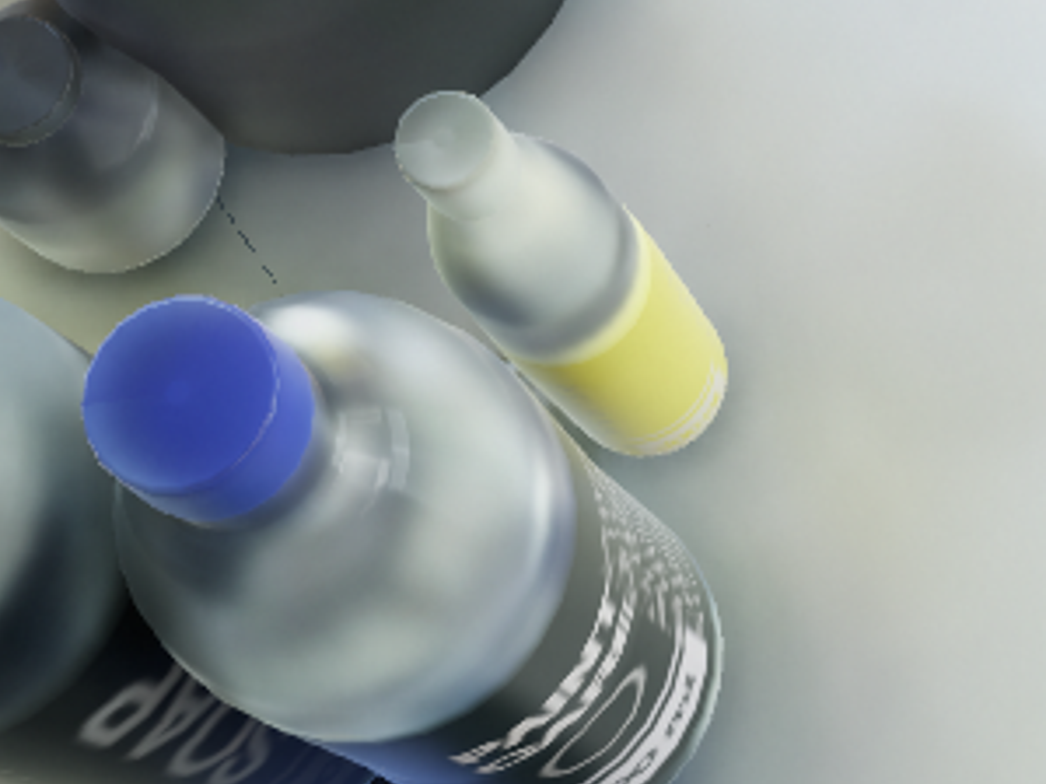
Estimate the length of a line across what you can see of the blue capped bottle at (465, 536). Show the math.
Real size ≈ 7.5 cm
Endpoints: (311, 742), (554, 420)
Apparent size = sqrt((554 - 311)^2 + (742 - 420)^2) = 403 px
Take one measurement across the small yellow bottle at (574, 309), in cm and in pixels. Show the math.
Real size ≈ 4.0 cm
Endpoints: (511, 363), (653, 244)
Apparent size = sqrt((653 - 511)^2 + (363 - 244)^2) = 185 px
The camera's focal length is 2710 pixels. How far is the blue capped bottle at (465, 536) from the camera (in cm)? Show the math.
Distance = focal length * real size / apparent size = 2710 * 7.5 / 403 = 50.4 cm
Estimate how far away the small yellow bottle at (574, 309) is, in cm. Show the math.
Distance = focal length * real size / apparent size = 2710 * 4.0 / 185 = 58.6 cm
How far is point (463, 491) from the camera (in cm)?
47.7
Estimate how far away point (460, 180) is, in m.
0.507
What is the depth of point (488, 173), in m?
0.509
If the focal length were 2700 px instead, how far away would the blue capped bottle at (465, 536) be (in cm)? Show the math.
Distance = focal length * real size / apparent size = 2700 * 7.5 / 403 = 50.2 cm
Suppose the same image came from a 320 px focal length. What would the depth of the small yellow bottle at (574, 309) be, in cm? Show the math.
Distance = focal length * real size / apparent size = 320 * 4.0 / 185 = 6.9 cm
